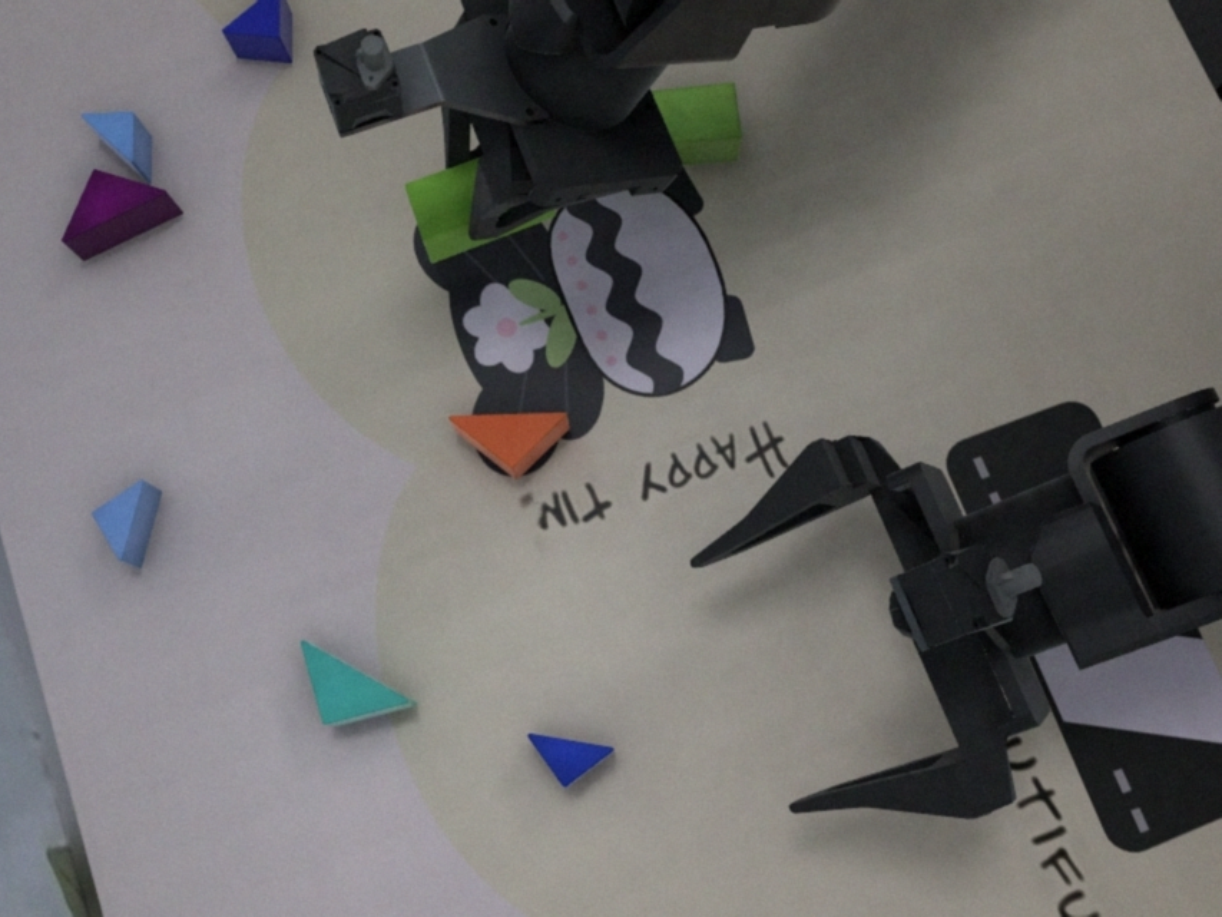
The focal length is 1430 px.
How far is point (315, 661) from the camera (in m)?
0.631
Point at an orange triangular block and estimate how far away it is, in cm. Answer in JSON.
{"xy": [533, 436], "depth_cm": 64.4}
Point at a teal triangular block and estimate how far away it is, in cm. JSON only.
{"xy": [338, 677], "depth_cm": 62.9}
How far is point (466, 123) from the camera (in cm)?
59.8
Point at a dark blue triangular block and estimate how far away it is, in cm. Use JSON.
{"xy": [578, 758], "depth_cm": 61.2}
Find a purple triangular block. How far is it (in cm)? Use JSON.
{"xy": [109, 195], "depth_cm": 68.9}
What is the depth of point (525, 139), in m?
0.530
